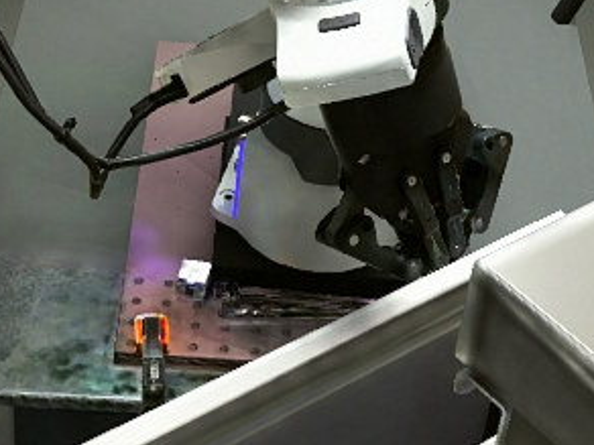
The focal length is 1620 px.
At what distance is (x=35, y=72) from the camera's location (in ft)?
5.42

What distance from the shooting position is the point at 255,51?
0.86m

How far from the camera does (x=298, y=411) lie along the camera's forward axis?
32.42 inches

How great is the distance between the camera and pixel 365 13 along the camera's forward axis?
0.78m

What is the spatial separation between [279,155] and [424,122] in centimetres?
53.1

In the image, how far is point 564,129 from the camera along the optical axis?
1.66m

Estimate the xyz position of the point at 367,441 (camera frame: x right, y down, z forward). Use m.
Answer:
(0.038, 0.120, 0.888)

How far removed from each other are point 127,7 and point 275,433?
1.01 m

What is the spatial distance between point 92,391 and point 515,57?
665 millimetres

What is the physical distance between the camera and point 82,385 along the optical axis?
1331 mm

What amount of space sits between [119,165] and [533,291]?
469mm

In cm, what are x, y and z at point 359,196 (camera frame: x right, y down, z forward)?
(3.3, -1.4, 85.3)

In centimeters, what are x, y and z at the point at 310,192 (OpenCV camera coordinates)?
(1.1, -2.5, 135.7)

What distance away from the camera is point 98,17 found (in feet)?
5.70

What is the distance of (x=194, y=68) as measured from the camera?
859mm

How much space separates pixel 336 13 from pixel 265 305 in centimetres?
63.5

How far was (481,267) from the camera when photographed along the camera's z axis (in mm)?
352
